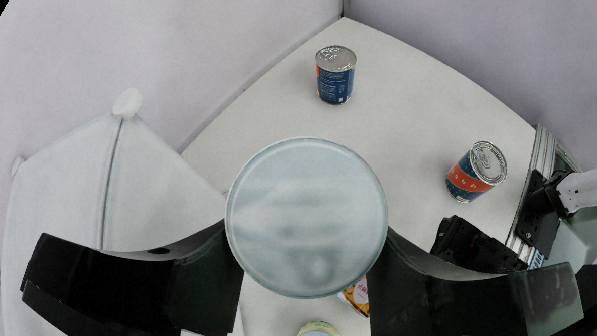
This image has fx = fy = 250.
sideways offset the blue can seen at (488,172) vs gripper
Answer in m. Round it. right 0.30
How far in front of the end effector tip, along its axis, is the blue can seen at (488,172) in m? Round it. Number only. 0.18
